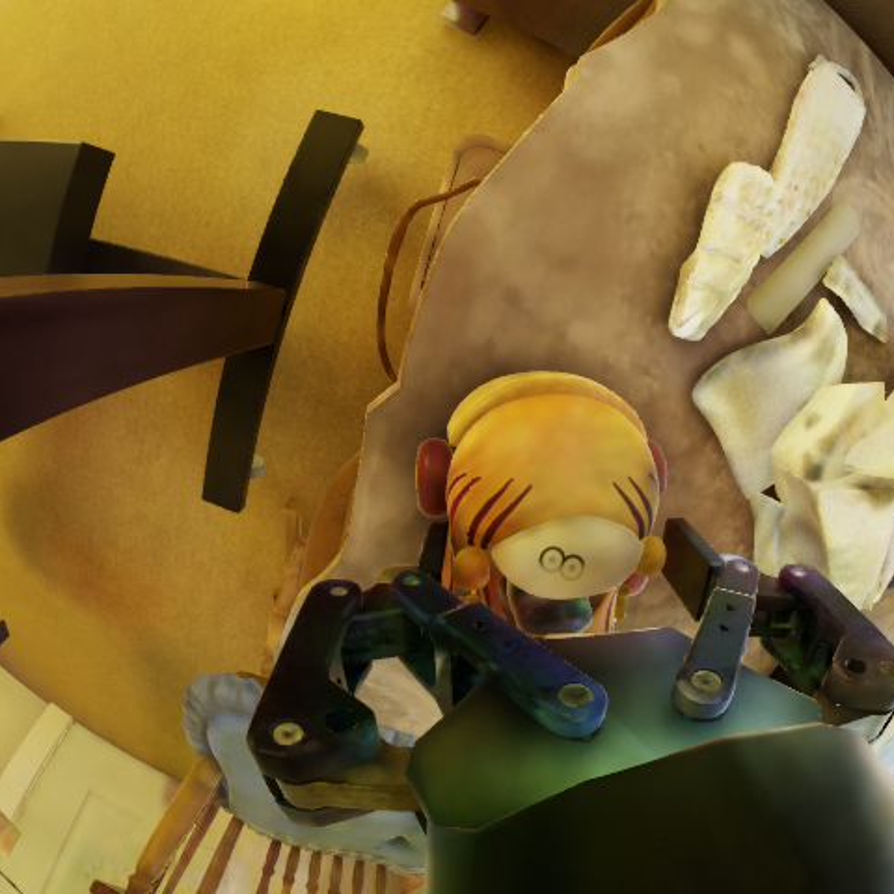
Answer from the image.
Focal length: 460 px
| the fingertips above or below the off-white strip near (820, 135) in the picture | below |
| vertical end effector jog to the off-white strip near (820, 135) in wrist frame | up by 19.1 centimetres |
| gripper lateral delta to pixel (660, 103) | right by 4.9 centimetres |
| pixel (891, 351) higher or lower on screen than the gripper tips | higher |
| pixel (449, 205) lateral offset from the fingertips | left by 6.0 centimetres |
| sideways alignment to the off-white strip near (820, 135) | right by 14.4 centimetres |
